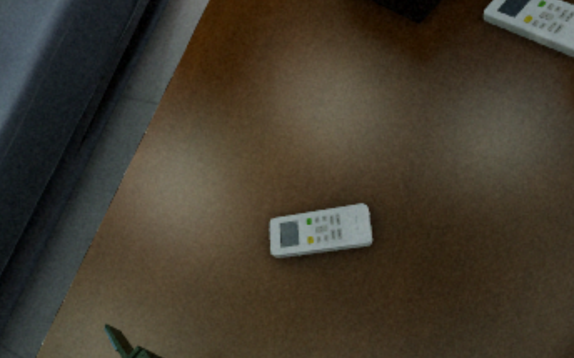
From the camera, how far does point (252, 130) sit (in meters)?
0.785

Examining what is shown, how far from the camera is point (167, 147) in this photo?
2.691ft

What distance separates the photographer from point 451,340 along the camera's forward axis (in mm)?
582

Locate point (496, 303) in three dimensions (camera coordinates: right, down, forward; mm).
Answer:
(231, 146, 587)

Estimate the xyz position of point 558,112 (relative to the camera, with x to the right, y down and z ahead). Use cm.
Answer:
(32.0, -7.3, 66.7)

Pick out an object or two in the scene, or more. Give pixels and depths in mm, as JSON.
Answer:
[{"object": "white remote control", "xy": [569, 30], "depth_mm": 693}]

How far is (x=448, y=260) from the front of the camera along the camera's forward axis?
622 mm

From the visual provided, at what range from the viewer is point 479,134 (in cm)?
68.2

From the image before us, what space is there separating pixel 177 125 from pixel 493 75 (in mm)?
464

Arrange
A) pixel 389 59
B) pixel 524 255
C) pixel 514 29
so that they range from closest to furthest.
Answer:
pixel 524 255 < pixel 514 29 < pixel 389 59

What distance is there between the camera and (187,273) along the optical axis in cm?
71.0

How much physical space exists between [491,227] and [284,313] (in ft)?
0.886

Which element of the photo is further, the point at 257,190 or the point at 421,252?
the point at 257,190

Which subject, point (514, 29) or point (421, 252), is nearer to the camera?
point (421, 252)

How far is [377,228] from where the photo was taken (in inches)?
26.10

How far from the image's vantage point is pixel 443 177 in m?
0.670

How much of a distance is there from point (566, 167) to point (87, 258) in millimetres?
672
